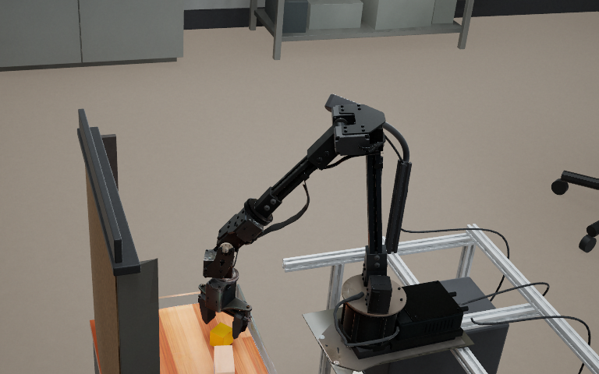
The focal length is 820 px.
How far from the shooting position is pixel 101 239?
41.90 inches

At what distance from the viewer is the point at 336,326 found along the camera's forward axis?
1.25m

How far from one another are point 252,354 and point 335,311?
0.595 feet

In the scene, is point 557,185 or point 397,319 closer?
point 397,319

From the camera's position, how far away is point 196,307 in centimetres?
145.2

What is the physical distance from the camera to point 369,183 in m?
1.20

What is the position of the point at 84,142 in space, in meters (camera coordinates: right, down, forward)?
(-0.300, -0.063, 1.151)

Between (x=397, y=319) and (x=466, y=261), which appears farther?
(x=466, y=261)

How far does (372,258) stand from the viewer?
4.151 ft

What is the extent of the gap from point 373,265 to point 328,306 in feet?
1.48

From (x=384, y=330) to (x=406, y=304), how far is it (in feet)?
0.23

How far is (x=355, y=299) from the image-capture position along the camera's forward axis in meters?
1.29

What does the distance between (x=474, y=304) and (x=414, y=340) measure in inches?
13.14

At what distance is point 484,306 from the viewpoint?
1.63 m

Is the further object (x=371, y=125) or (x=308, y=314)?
(x=308, y=314)

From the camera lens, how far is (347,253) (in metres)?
1.63

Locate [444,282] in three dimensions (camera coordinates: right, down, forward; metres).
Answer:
(0.296, 0.195, 1.685)

